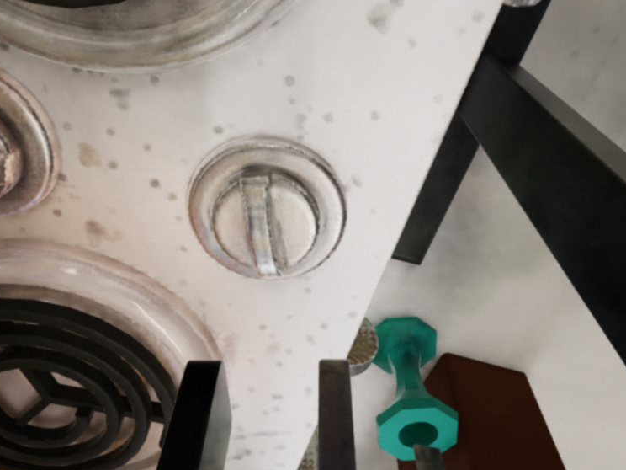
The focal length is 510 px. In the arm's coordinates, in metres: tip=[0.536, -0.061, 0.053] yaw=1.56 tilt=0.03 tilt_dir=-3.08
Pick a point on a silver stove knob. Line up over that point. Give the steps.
Silver stove knob: pixel (267, 220)
Going straight down, the gripper lands at: (291, 223)
Offset right in the image ≈ -0.007 m
Offset up in the image ≈ 0.007 m
Image right, in the arm's axes = (cos(yaw), sin(yaw)) = (cos(1.56), sin(1.56)) = (0.011, 1.000)
Image up, in the arm's axes = (-sin(yaw), cos(yaw)) = (-1.000, 0.011)
Move = offset right × image right + offset up × image up = -0.007 × (0.011, 1.000) + 0.007 × (-1.000, 0.011) = (-0.007, -0.007) m
Target = tip + move = (0.536, -0.061) + (-0.007, -0.007) = (0.529, -0.068) m
Length of the move = √((-0.007)² + (-0.007)²) = 0.010 m
Lined up already (within 0.02 m)? 0.010 < 0.02, so yes
